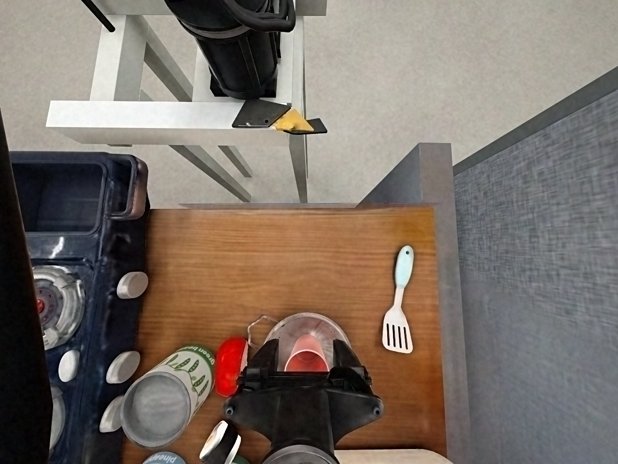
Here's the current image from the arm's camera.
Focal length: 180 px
**Question:** Estimate the true distance between the point at [337, 254] and the white spatula at [400, 317]. Reply in plain English.
**Answer:** Straight line: 4.3 inches.

**Question:** Can you measure the point at [284, 54] to the point at [156, 451]? Reply in plain English.
**Answer:** They're about 21.1 inches apart.

**Question:** Distance of the point at [210, 316] relative to the point at [77, 440]? Reply in plain English.
**Answer:** Just about 5.7 inches.

**Question:** What distance is there between the point at [401, 347] and the point at [175, 311]? Reply in plain English.
**Answer:** ~11.1 inches

**Question:** Tell me which of the point at [284, 54] and the point at [77, 440] sits nearer to the lens. Reply in plain English.
**Answer:** It looks like the point at [77, 440] is nearer.

